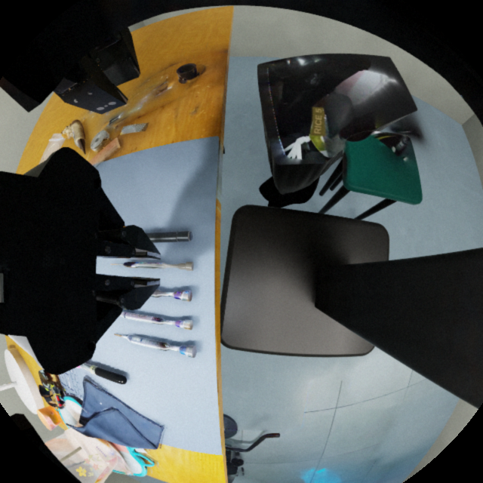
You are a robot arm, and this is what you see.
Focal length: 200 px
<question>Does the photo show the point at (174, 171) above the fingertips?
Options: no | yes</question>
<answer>yes</answer>
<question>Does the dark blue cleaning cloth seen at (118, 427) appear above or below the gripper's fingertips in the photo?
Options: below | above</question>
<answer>below</answer>
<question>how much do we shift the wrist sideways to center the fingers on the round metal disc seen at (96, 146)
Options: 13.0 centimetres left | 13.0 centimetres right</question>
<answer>13.0 centimetres left</answer>
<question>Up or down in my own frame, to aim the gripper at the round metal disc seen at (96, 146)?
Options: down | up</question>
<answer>up</answer>
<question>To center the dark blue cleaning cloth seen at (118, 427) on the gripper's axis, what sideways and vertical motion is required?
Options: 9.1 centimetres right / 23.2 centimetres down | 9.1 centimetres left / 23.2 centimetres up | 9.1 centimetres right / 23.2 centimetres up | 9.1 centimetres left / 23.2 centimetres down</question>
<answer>9.1 centimetres left / 23.2 centimetres down</answer>
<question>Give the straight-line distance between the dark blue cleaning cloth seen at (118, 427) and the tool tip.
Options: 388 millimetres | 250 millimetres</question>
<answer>250 millimetres</answer>
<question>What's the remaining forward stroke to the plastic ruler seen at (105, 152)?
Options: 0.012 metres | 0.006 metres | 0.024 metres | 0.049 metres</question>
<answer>0.024 metres</answer>
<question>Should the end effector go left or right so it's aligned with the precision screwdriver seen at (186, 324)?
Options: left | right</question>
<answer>right</answer>
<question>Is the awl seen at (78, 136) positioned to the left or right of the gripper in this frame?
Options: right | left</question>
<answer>left</answer>
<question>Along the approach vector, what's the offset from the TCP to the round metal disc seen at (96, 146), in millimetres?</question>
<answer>20 millimetres</answer>
